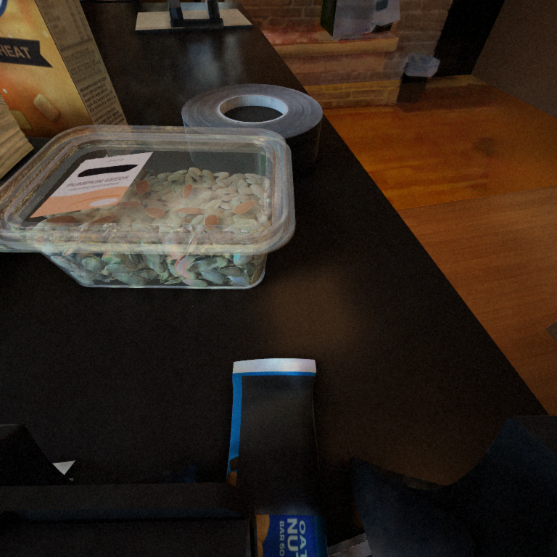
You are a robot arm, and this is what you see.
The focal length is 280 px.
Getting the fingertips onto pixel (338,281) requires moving 5.0cm to the right, 6.3cm up and 10.5cm forward.
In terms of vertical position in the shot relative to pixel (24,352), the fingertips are further down.
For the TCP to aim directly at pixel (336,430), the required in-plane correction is 3.5cm to the right and 0.4cm up.
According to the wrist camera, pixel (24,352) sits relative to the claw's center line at 3.2cm up.
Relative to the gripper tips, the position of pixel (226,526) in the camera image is lower.
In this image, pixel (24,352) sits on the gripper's left.
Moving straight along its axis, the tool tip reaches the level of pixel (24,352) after 5.4cm.
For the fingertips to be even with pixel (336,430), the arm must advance 1.8cm.
